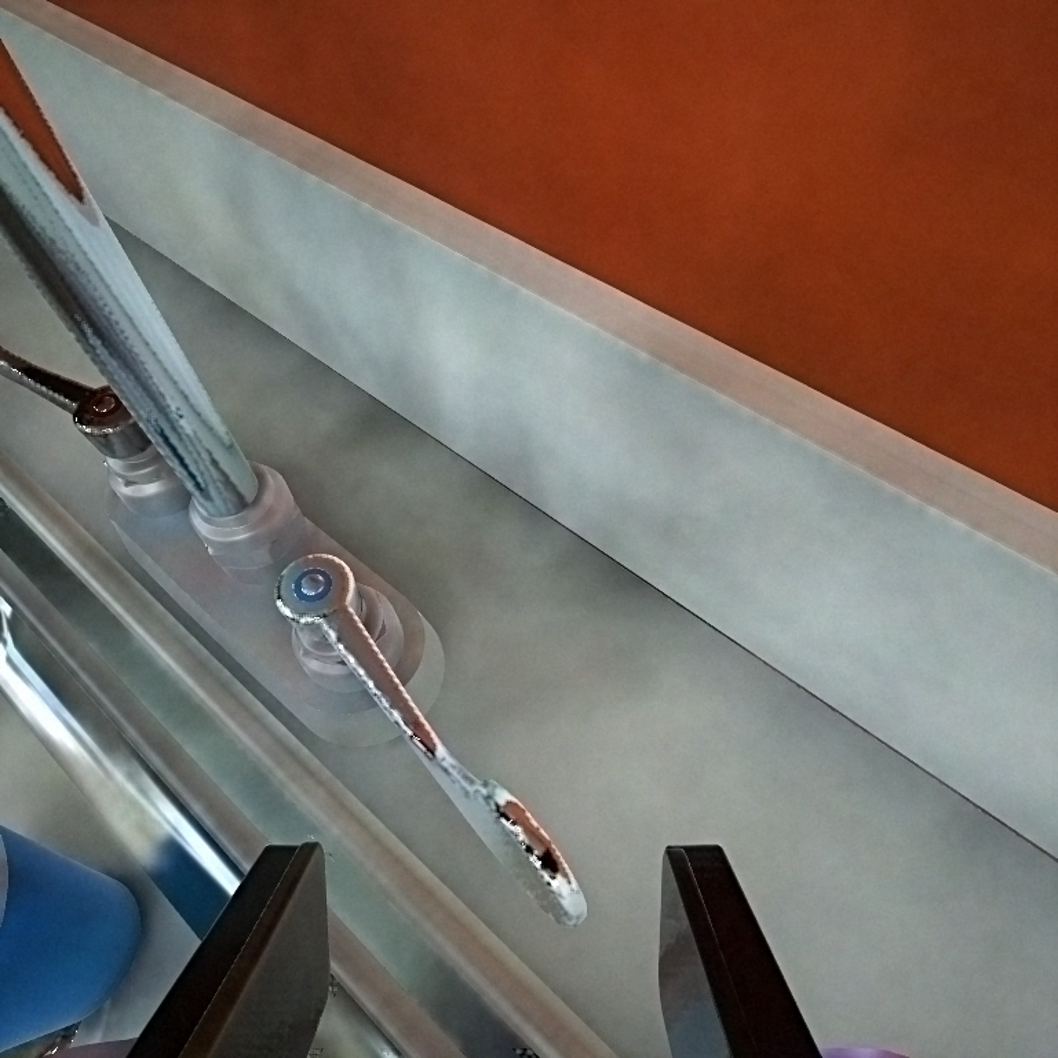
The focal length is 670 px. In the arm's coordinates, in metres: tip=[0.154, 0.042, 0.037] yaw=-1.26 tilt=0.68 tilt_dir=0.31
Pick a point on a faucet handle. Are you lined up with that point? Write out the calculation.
Faucet handle: pixel (498, 820)
Where the gripper would land if lowered straight down: (515, 931)
Offset right in the picture ≈ -0.001 m
Offset up in the picture ≈ 0.013 m
Picture right, in the arm's axes = (cos(yaw), sin(yaw)) = (cos(-1.26), sin(-1.26)) = (0.306, -0.952)
Picture up, in the arm's axes = (-sin(yaw), cos(yaw)) = (0.952, 0.306)
Move = offset right * picture right + offset up * picture up = -0.001 * (0.306, -0.952) + 0.013 * (0.952, 0.306) = (0.012, 0.005) m
New position = tip + move = (0.154, 0.042) + (0.012, 0.005) = (0.166, 0.047) m
Length of the move = sqrt(0.012^2 + 0.005^2) = 0.013 m
Lined up (within 0.02 m)? 0.013 < 0.02, so yes
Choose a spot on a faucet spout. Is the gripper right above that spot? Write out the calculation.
Faucet spout: pixel (55, 259)
Where the gripper would land if lowered straight down: (515, 931)
Offset right in the picture ≈ -0.086 m
Offset up in the picture ≈ 0.105 m
Picture right, in the arm's axes = (cos(yaw), sin(yaw)) = (cos(-1.26), sin(-1.26)) = (0.306, -0.952)
Picture up, in the arm's axes = (-sin(yaw), cos(yaw)) = (0.952, 0.306)
Move = offset right * picture right + offset up * picture up = -0.086 * (0.306, -0.952) + 0.105 * (0.952, 0.306) = (0.074, 0.114) m
New position = tip + move = (0.154, 0.042) + (0.074, 0.114) = (0.228, 0.156) m
Length of the move = sqrt(0.074^2 + 0.114^2) = 0.136 m
Lined up (within 0.02 m)? 0.136 >= 0.02, so no
